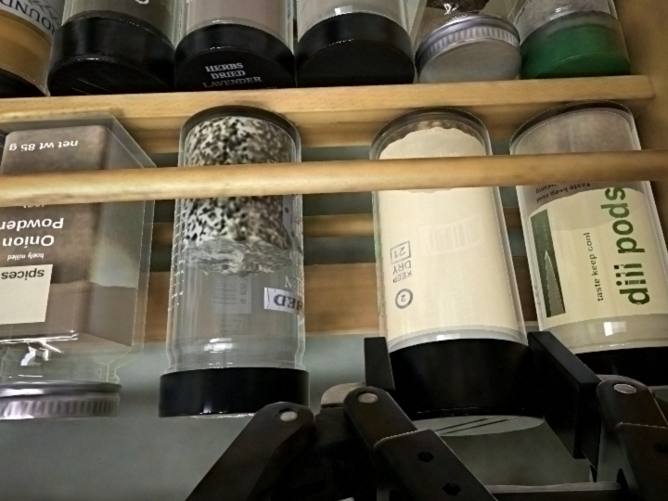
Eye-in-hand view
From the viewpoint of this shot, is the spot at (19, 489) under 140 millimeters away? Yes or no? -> no
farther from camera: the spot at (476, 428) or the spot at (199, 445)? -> the spot at (199, 445)
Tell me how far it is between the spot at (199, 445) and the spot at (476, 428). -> roughly 120 millimeters
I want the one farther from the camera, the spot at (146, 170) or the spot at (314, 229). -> the spot at (314, 229)
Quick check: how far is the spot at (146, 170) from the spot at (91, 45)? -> roughly 73 millimeters
